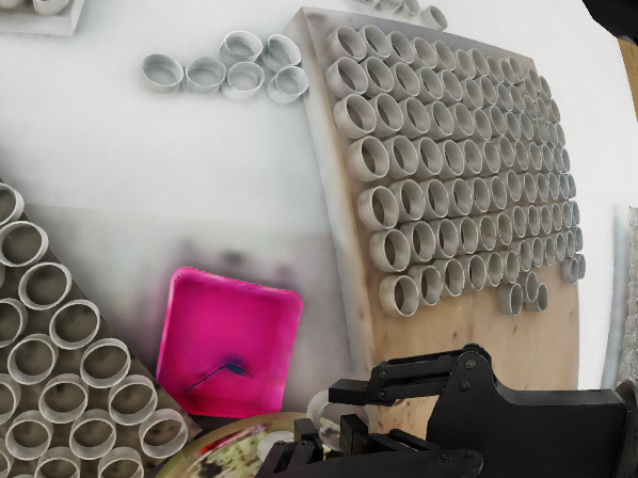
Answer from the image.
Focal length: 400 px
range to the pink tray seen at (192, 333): 289 mm.
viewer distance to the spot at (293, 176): 343 mm.
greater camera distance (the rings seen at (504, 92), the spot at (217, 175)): The rings seen at (504, 92).
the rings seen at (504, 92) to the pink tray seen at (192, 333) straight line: 429 mm.
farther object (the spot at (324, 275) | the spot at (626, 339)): The spot at (626, 339).
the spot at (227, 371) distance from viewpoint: 300 mm.
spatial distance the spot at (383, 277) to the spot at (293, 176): 114 mm.
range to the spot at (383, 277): 334 mm.
